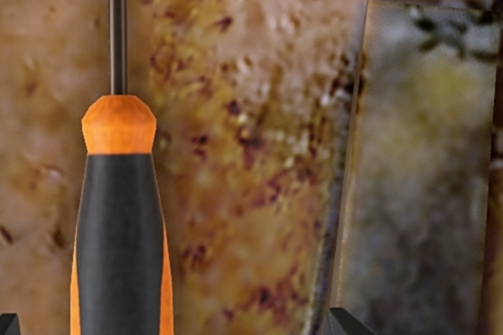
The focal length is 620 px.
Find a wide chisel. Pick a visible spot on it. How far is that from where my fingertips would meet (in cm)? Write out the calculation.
Where the fingertips would meet: pixel (172, 334), depth ≈ 11.7 cm
Wide chisel: pixel (404, 136), depth ≈ 19.3 cm
Forward = object depth − fingertip depth = 19.3 − 11.7 = 7.6 cm
Right of the fingertips ≈ 7.2 cm
Down from the fingertips ≈ -3.8 cm
Straight-line distance = √(forward² + right² + down²) = √(7.6² + 7.2² + (-3.8)²) = 11.1 cm
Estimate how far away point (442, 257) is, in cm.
19.1
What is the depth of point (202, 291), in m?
0.200
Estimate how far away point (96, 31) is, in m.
0.196
